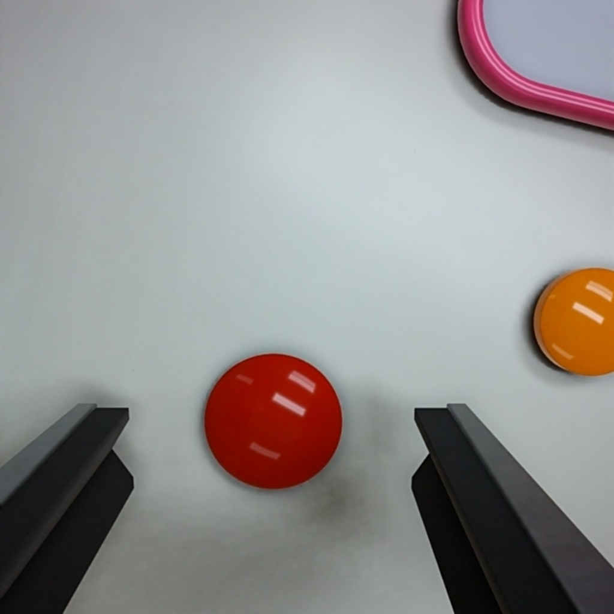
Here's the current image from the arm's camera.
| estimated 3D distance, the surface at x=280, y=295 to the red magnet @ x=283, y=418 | 34 millimeters |
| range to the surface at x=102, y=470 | 126 millimeters |
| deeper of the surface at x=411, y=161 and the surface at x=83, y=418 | the surface at x=411, y=161 |
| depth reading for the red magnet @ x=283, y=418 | 158 millimeters |
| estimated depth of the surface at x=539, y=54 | 153 millimeters |
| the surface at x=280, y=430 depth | 158 millimeters |
